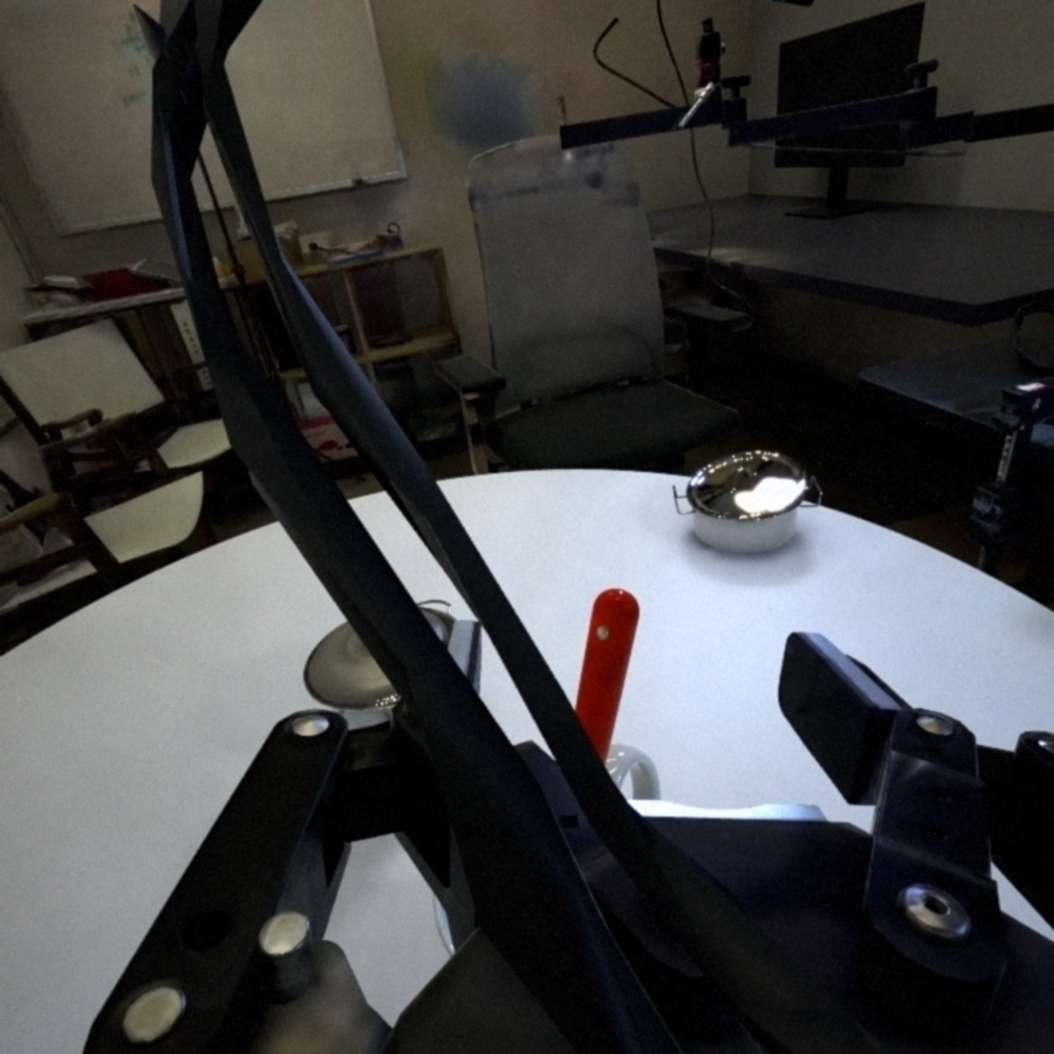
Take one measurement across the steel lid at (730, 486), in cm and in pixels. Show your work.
Physical size ≈ 9.9 cm
Edge pixels: (686, 492), (805, 477)
Size in pixels = √((805 − 686)² + (492 − 477)²) = 120 px
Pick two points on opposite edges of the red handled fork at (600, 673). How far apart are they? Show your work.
Physical size ≈ 1.7 cm
Edge pixels: (582, 670), (625, 679)
Size in pixels = √((625 − 582)² + (679 − 670)²) = 44 px
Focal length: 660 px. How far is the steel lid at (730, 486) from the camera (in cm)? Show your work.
Depth = focal length × physical size ÷ size in pixels = 660 × 9.9 ÷ 120 = 54.5 cm
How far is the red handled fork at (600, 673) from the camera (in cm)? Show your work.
Depth = focal length × physical size ÷ size in pixels = 660 × 1.7 ÷ 44 = 25.5 cm
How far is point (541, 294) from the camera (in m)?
1.47
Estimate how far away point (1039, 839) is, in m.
0.11
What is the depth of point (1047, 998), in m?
0.07
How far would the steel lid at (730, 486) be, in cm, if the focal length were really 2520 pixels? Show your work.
Depth = focal length × physical size ÷ size in pixels = 2520 × 9.9 ÷ 120 = 207.9 cm
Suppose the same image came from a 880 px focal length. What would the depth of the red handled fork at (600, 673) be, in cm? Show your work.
Depth = focal length × physical size ÷ size in pixels = 880 × 1.7 ÷ 44 = 34.0 cm
